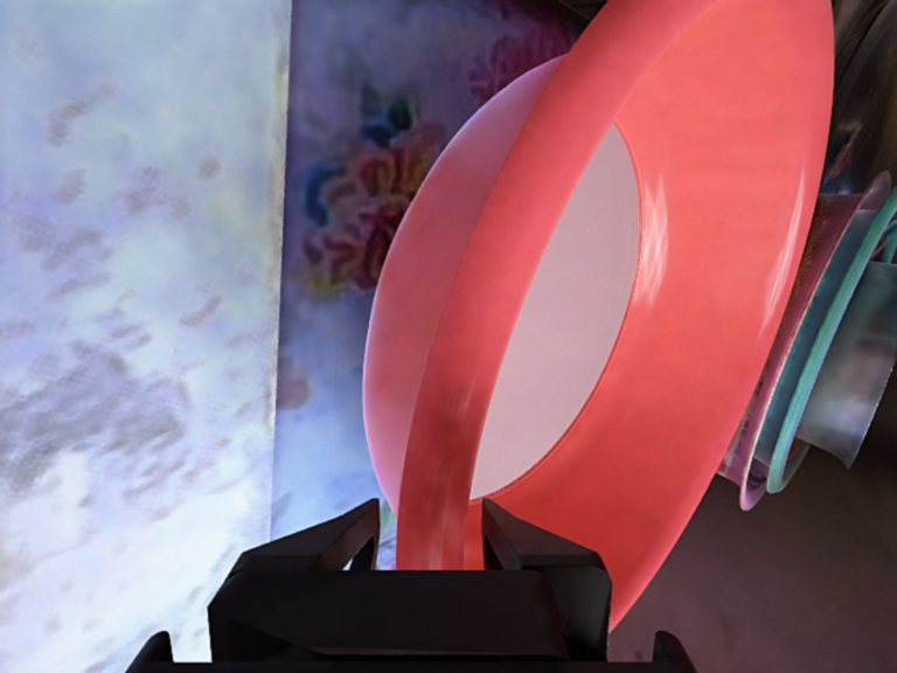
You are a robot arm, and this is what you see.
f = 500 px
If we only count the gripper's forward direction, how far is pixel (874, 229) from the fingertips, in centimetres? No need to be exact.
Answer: 24
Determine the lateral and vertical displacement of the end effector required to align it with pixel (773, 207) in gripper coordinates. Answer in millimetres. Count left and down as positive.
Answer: -227, -115
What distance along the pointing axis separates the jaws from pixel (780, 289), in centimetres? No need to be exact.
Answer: 20
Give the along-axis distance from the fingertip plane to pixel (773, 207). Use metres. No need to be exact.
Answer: 0.19
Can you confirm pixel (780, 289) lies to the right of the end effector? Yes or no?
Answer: Yes
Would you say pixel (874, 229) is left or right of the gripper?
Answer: right
